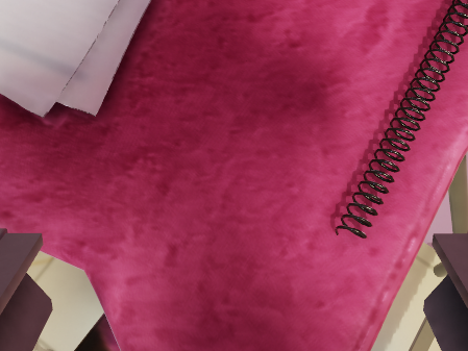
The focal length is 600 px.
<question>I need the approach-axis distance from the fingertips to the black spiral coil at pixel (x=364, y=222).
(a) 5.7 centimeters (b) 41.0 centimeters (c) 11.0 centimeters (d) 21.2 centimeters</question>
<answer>c</answer>
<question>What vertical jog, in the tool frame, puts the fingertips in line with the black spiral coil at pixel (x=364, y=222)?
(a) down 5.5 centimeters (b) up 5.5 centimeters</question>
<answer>a</answer>
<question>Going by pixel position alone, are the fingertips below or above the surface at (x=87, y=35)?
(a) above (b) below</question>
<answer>b</answer>
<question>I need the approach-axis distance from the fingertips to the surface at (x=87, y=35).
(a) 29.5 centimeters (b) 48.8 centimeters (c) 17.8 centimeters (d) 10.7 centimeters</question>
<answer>c</answer>
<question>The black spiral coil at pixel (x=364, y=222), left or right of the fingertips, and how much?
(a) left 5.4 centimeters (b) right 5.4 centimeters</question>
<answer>b</answer>
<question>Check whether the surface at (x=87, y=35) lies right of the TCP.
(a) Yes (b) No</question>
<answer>b</answer>
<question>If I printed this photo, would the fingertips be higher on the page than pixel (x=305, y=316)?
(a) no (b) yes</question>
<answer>b</answer>
